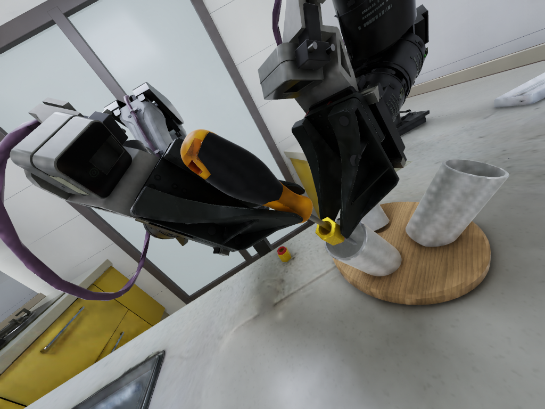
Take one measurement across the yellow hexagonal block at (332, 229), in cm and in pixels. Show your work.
Actual size ≈ 2.2 cm
Endpoints: (324, 241), (337, 223)
Size in the image = √((337 - 324)² + (241 - 223)²) = 22 px
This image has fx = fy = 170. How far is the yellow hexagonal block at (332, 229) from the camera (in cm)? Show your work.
Depth = focal length × actual size / size in the image = 170 × 2.2 / 22 = 17.0 cm
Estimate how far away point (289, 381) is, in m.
0.199
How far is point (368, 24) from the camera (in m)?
0.146
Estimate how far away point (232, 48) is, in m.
1.174
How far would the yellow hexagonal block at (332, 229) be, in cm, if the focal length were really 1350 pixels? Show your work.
Depth = focal length × actual size / size in the image = 1350 × 2.2 / 22 = 135.0 cm
